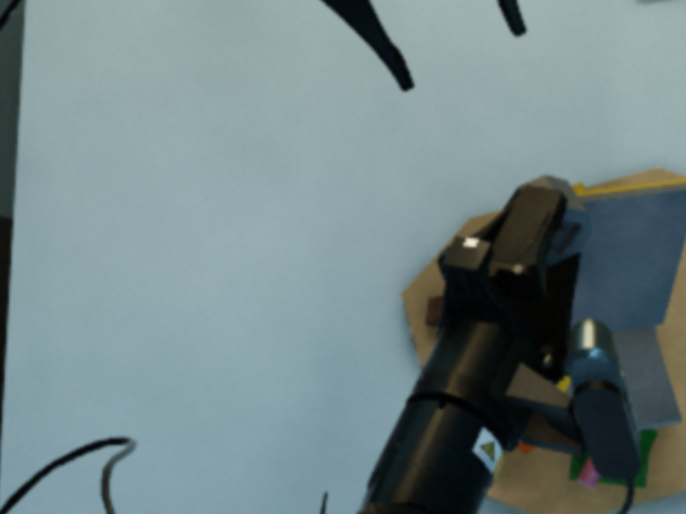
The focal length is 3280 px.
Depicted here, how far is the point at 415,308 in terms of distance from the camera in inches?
78.92

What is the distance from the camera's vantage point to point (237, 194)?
2051 millimetres

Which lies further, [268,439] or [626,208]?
[268,439]

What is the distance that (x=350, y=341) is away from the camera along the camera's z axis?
6.606 feet

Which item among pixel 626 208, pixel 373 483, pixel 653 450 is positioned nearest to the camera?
pixel 373 483

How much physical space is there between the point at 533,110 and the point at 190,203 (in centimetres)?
22.3

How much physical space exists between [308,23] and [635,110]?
216 mm

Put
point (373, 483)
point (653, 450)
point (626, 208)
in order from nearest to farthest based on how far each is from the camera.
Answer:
point (373, 483) < point (626, 208) < point (653, 450)

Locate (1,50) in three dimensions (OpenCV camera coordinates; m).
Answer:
(-0.303, -0.184, 2.912)

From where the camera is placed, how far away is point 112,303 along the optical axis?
2033 mm

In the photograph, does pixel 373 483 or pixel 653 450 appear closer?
pixel 373 483

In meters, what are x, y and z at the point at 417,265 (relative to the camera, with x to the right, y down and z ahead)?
(0.046, 0.006, 2.027)

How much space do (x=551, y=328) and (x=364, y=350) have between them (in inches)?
11.92

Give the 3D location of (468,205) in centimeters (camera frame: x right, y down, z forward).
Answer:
(7.8, -3.2, 203.8)

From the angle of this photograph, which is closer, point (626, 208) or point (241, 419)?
point (626, 208)

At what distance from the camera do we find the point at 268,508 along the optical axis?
198.2 centimetres

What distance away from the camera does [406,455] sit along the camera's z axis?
5.358 ft

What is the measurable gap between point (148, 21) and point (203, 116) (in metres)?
0.076

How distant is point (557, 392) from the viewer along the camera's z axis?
164.3 centimetres

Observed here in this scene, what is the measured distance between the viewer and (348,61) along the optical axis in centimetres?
207.6

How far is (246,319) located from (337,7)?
0.359 meters

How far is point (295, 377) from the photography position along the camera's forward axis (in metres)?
2.008

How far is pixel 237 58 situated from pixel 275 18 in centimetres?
3.6
